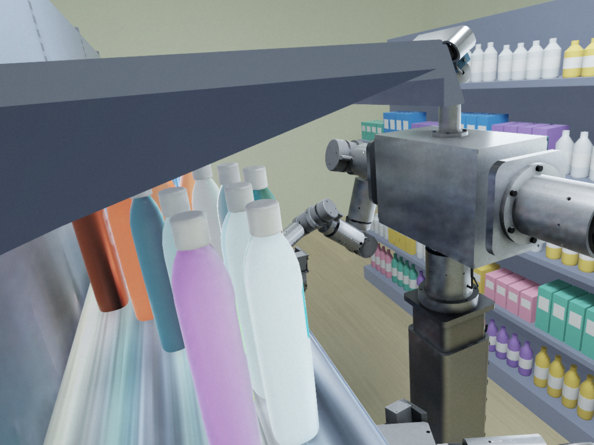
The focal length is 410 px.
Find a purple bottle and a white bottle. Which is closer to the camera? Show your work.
Purple bottle: at (213, 320), depth ~ 28.4 cm
White bottle: at (292, 376), depth ~ 32.4 cm
Comparison: 28.4 < 32.4
Closer: purple bottle
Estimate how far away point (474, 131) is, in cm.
84.6
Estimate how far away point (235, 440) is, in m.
0.32
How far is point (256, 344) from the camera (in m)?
0.33
